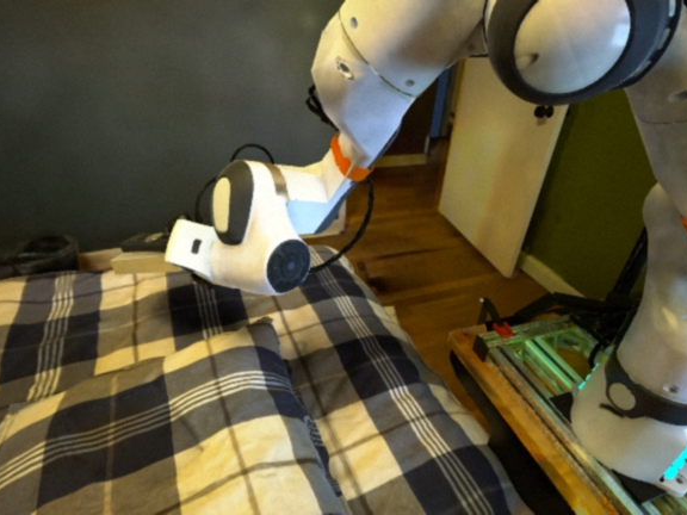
the spot at pixel <513, 218> vs the spot at pixel <154, 508>, which is further away -> the spot at pixel <513, 218>
Which has the larger distance to the camera, the spot at pixel <465, 365> or the spot at pixel <596, 104>? -> the spot at pixel <596, 104>
What's the distance between the spot at pixel <596, 104> and the spot at pixel <513, 218>? Roughly is fine. -> about 64 centimeters
